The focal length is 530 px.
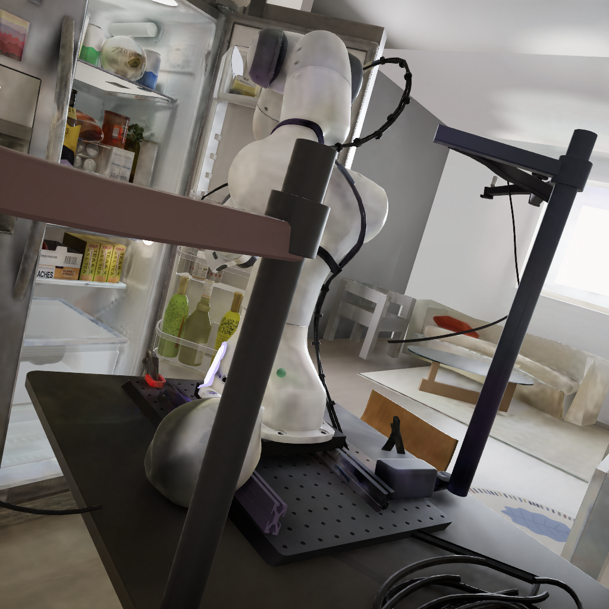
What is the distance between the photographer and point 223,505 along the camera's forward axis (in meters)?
0.420

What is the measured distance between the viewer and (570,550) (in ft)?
3.266

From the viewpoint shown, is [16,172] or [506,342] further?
[506,342]

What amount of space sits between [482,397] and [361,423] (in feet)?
1.014

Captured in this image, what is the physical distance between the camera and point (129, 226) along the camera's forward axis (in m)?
0.276

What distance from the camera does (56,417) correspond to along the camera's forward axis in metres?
0.713

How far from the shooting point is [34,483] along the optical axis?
172.8cm

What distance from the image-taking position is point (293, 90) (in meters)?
0.828

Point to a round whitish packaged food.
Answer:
(129, 62)

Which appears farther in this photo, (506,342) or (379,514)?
(506,342)

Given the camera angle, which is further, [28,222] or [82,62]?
[82,62]

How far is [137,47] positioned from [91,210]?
163.2 centimetres

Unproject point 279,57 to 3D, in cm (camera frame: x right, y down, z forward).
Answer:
(-4.4, -42.5, 92.2)

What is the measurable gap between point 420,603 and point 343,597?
90mm

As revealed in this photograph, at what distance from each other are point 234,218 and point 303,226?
2.47 inches

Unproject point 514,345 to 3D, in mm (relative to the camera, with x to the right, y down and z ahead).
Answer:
(312, 61, 793)

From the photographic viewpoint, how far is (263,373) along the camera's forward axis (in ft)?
1.323

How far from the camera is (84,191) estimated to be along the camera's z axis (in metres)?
0.253

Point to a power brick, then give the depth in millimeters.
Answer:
(402,479), 747 millimeters

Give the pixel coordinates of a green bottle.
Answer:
(175,315)
